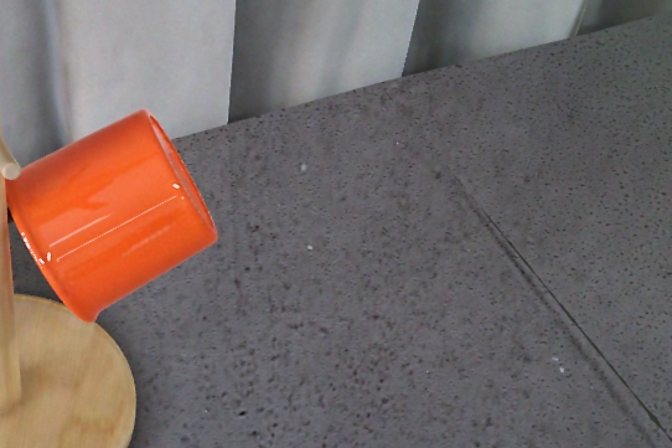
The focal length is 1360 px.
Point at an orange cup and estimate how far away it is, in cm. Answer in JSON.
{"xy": [146, 196], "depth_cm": 54.4}
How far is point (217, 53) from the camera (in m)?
0.74
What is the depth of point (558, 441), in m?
0.68
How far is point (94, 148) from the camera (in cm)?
55.3
